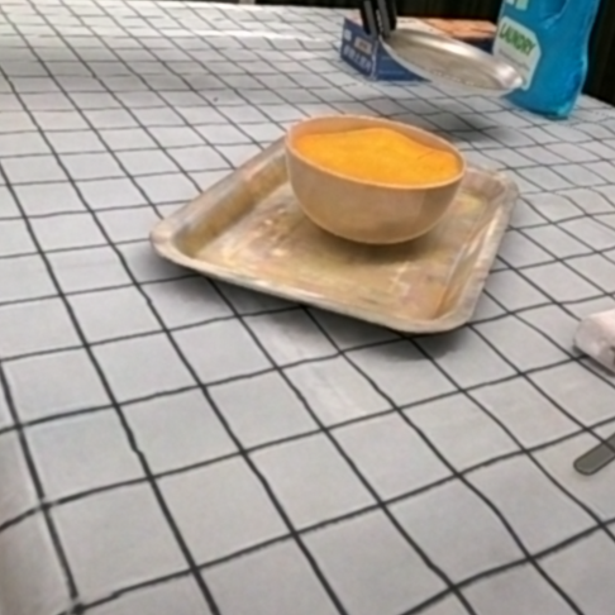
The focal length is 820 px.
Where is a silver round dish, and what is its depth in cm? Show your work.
Location: (468, 62)
Edges: (379, 39), (520, 86)
Apparent size = sqrt((520 - 379)^2 + (86 - 39)^2) = 149 px
True size ≈ 13.7 cm
Distance from the camera = focal length * true size / apparent size = 820 * 13.7 / 149 = 75.4 cm
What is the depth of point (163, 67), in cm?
82.1
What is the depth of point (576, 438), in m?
0.379
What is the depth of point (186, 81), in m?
0.785
